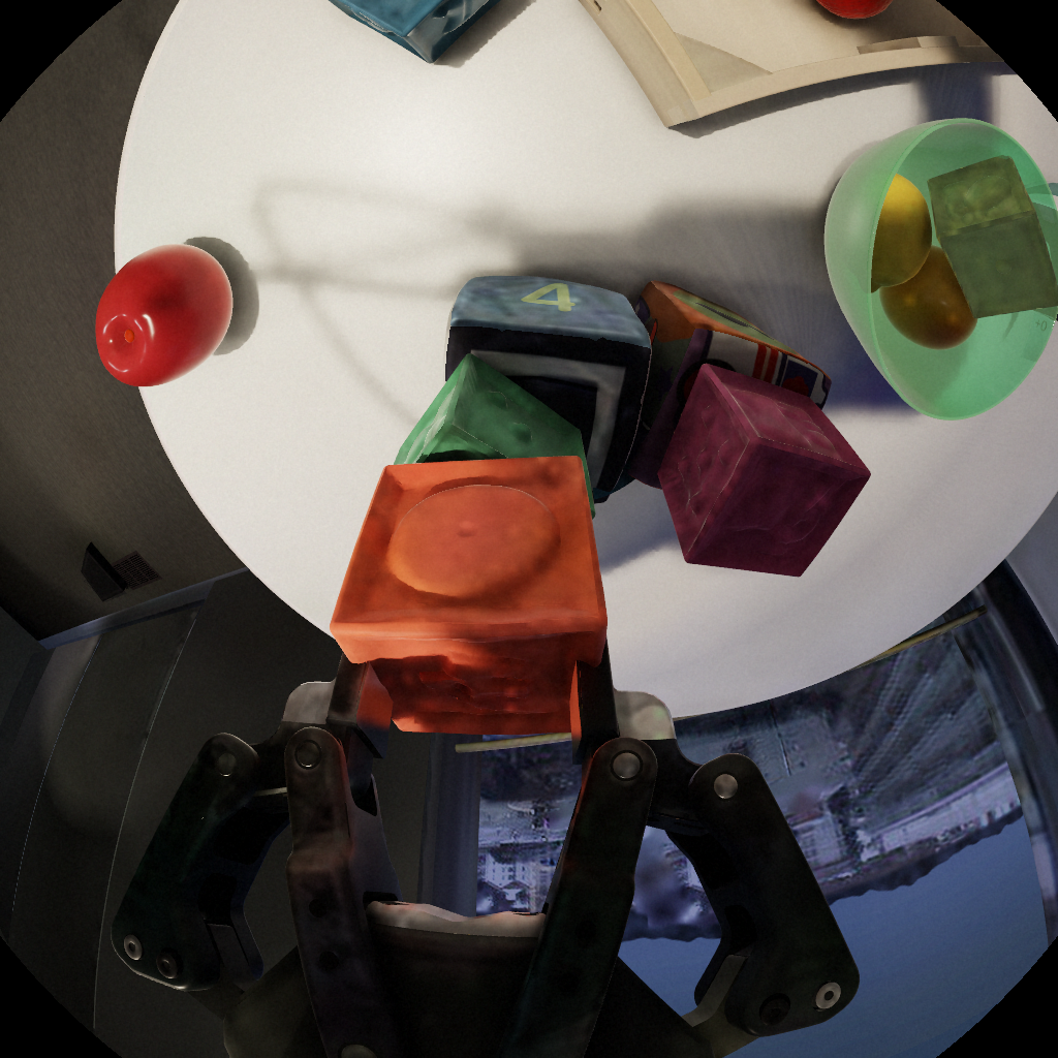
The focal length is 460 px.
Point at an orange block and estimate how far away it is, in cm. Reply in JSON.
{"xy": [430, 579], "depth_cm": 9.0}
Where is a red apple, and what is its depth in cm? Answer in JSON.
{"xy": [157, 331], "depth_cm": 14.7}
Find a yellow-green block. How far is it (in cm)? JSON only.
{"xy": [956, 235], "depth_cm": 10.4}
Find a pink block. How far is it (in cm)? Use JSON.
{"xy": [753, 510], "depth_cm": 13.7}
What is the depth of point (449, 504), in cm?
10.6
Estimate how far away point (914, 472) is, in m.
0.281
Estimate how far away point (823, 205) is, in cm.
16.3
